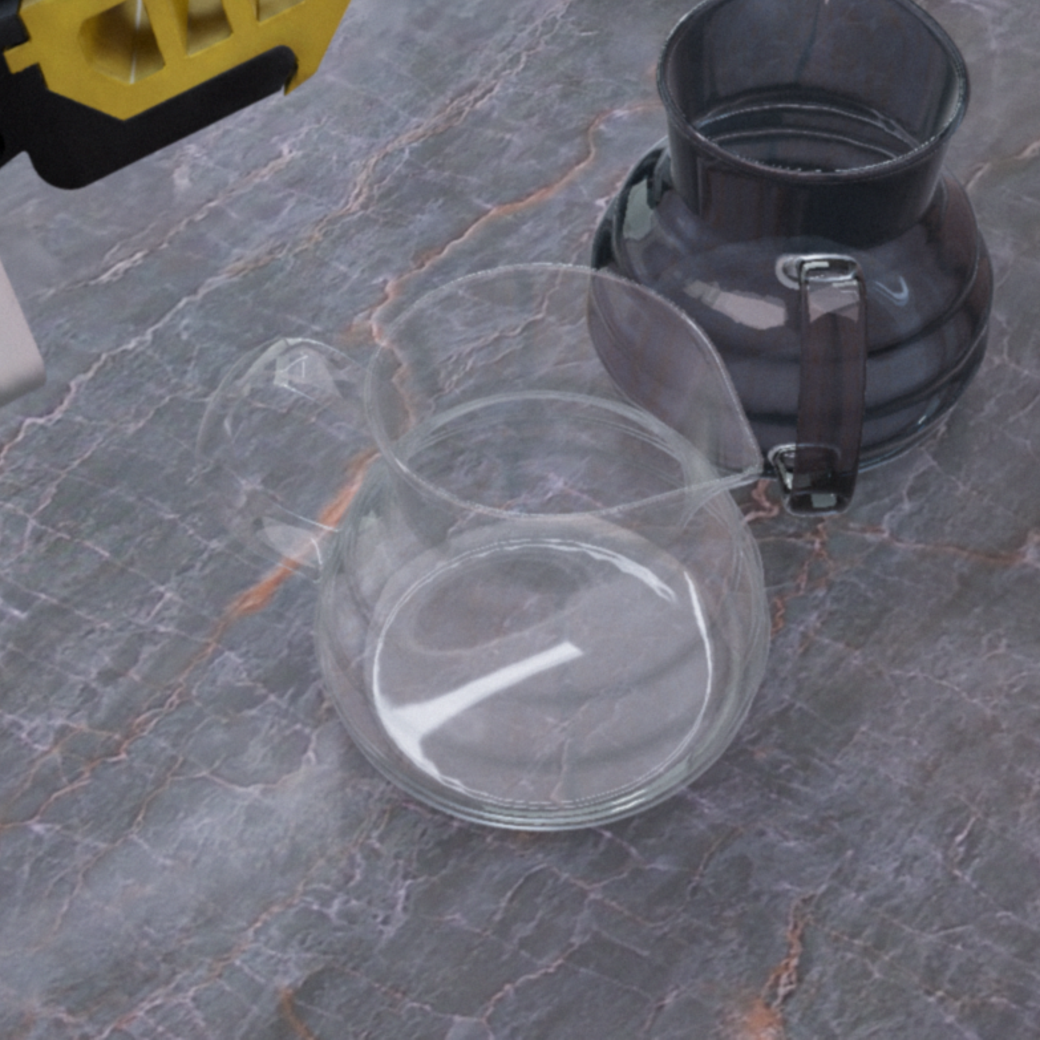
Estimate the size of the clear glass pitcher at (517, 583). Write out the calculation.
Physical size: about 12.2 cm
Edge pixels: (423, 296), (597, 825)
Apparent size = sqrt((597 - 423)^2 + (825 - 296)^2) = 557 px
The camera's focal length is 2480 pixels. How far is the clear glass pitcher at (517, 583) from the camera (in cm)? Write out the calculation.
Depth = focal length * physical size / apparent size = 2480 * 12.2 / 557 = 54.3 cm
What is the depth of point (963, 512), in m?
0.627
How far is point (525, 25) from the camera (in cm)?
75.8
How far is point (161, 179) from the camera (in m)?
0.710
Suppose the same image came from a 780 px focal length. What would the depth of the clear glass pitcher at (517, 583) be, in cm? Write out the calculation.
Depth = focal length * physical size / apparent size = 780 * 12.2 / 557 = 17.1 cm
